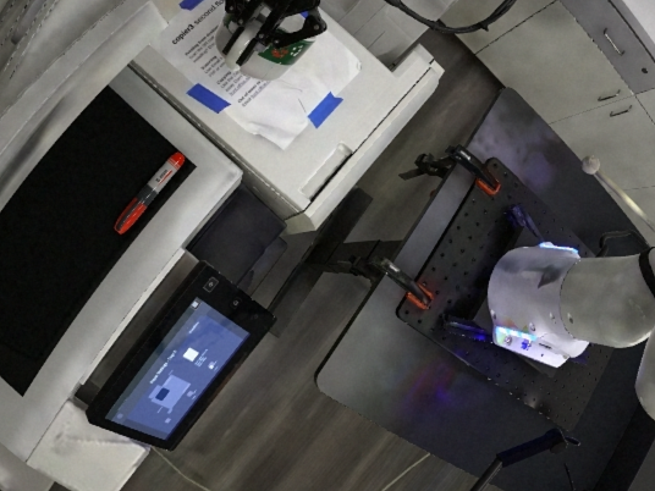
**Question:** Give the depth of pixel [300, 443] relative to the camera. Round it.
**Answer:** 66 in.

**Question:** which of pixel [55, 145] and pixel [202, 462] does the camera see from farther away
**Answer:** Pixel [202, 462].

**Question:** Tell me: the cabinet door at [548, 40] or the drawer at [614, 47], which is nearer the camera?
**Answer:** The drawer.

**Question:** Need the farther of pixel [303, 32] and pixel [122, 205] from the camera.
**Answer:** Pixel [122, 205].

